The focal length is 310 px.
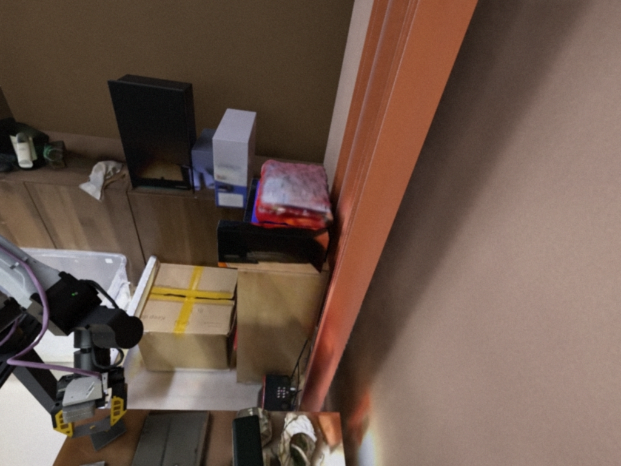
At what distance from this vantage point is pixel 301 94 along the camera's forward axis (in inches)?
59.92

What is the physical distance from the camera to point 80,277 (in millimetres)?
1534

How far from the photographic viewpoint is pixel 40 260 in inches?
57.39

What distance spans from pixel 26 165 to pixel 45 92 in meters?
0.426

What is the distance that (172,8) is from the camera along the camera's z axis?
4.223 feet

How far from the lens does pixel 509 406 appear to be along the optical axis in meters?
0.323

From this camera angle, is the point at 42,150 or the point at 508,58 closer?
the point at 508,58

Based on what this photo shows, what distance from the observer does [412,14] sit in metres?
0.392

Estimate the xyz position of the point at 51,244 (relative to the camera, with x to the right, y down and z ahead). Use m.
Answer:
(-1.195, 0.055, 1.445)

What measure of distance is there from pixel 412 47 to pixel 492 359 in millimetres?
358

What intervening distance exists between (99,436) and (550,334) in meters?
0.801

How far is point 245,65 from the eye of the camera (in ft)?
4.698

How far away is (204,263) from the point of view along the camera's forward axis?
155.9cm

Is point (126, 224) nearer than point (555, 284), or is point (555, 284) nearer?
point (555, 284)

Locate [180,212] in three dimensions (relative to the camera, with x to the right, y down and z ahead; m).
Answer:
(-0.567, -0.089, 1.363)

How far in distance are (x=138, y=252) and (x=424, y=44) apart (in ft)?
5.012

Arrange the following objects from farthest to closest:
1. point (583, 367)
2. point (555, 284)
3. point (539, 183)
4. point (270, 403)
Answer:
point (270, 403), point (539, 183), point (555, 284), point (583, 367)
